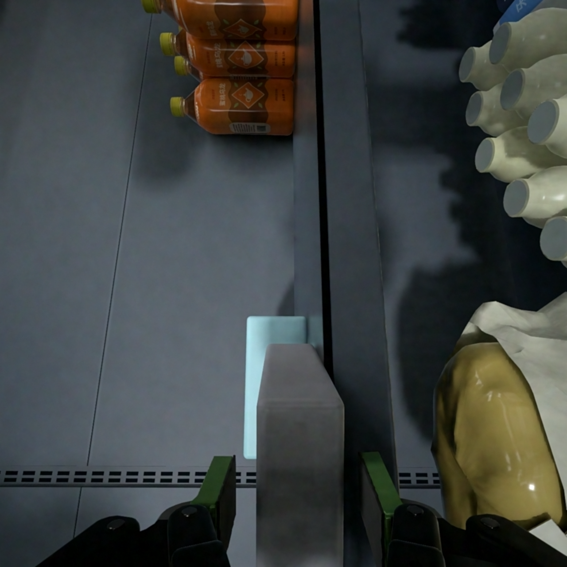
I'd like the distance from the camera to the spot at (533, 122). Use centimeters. 34.8 cm
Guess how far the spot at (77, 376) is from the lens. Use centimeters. 53.9 cm
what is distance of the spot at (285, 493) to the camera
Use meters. 0.133 m
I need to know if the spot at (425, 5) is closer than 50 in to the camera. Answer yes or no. yes
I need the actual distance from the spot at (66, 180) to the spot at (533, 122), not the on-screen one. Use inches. 28.2 in
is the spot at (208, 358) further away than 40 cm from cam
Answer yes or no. yes
